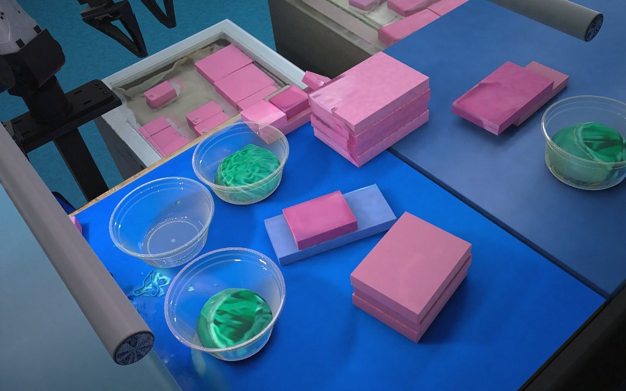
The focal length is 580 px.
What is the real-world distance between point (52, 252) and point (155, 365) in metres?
0.209

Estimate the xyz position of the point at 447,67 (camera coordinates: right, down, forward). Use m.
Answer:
(0.233, -0.222, 1.005)

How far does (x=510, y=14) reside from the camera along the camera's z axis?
3.603ft

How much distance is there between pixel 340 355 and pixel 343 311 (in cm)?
5.7

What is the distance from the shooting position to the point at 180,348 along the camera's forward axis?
0.683 m

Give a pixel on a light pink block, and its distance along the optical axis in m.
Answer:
[385, 85], 0.853 m

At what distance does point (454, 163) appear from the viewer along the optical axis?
84.6 cm

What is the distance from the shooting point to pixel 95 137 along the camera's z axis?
2.151m

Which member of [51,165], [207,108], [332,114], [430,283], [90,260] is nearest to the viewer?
[90,260]

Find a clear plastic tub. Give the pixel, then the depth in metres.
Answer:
[161,235], 0.803 metres

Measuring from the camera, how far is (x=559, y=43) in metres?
1.022

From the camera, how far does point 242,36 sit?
1.409 metres

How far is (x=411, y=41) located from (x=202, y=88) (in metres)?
0.524

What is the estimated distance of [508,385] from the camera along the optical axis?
61.6cm

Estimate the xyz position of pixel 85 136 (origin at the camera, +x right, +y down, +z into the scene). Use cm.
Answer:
(-84.8, -22.0, 216.0)

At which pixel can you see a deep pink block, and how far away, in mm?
[500, 99], 876 mm

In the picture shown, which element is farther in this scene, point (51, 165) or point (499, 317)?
point (51, 165)

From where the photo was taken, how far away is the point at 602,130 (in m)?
0.792

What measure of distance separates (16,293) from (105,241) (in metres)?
0.476

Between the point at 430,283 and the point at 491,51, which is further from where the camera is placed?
the point at 491,51
